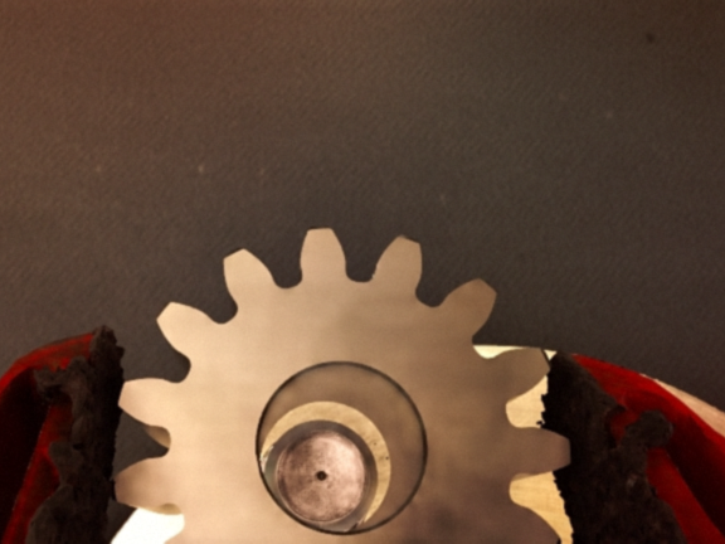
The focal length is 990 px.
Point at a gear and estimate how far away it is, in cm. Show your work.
Position in the image: (455, 476)
Edge pixels: (119, 384), (537, 384)
Size in the image = 537 - 119 = 418 px
Actual size ≈ 3.9 cm
Distance from the camera = focal length × actual size / size in the image = 990 × 3.9 / 418 = 9.2 cm
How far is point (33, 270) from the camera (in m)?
0.17
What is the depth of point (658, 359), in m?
0.16
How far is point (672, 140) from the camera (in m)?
0.17
